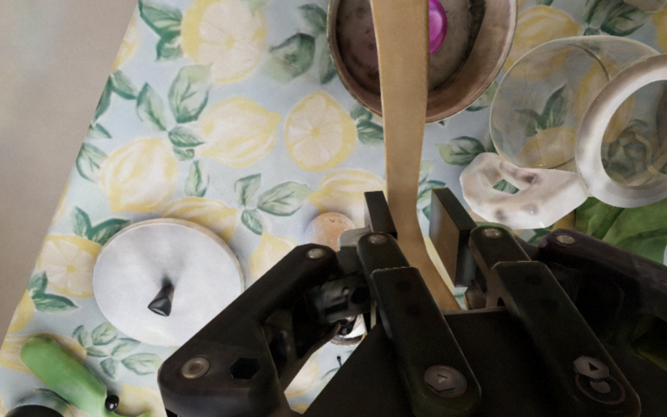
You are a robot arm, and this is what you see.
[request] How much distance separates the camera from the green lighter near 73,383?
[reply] roughly 48.1 cm
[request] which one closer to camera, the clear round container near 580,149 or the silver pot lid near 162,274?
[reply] the clear round container
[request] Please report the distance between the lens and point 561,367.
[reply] roughly 7.5 cm
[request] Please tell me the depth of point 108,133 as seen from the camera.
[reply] roughly 41.1 cm
